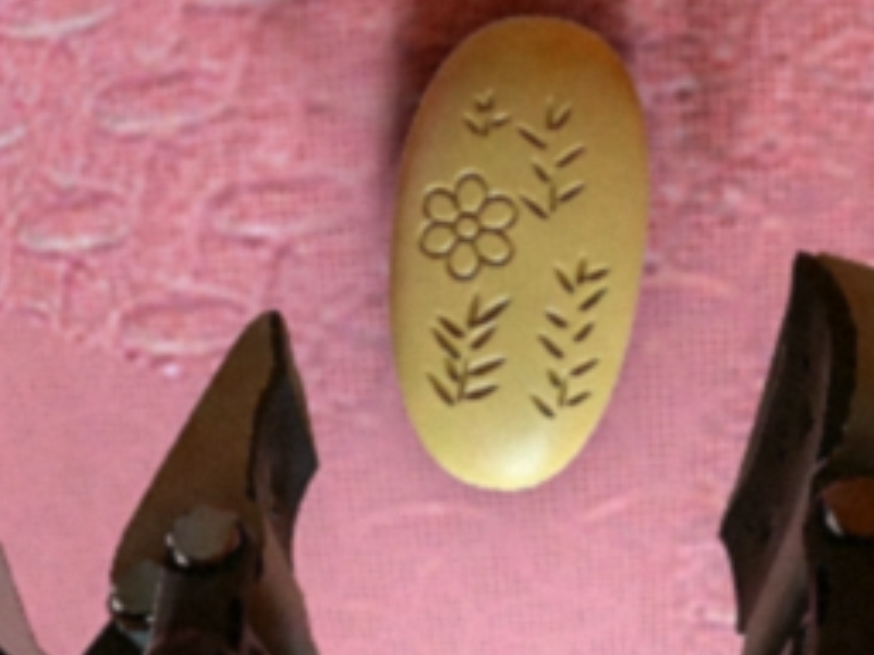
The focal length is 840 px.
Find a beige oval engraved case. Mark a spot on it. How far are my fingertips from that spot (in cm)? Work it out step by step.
Where the fingertips would meet: at (526, 320), depth ≈ 13.2 cm
Beige oval engraved case: at (500, 349), depth ≈ 13.1 cm
Forward = object depth - fingertip depth = 13.1 - 13.2 = -0.1 cm
Right of the fingertips ≈ -0.4 cm
Down from the fingertips ≈ 0.5 cm
Straight-line distance = √(forward² + right² + down²) = √((-0.1)² + (-0.4)² + 0.5²) = 0.6 cm
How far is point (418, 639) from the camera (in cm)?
16.8
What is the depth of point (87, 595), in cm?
16.8
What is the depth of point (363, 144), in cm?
15.2
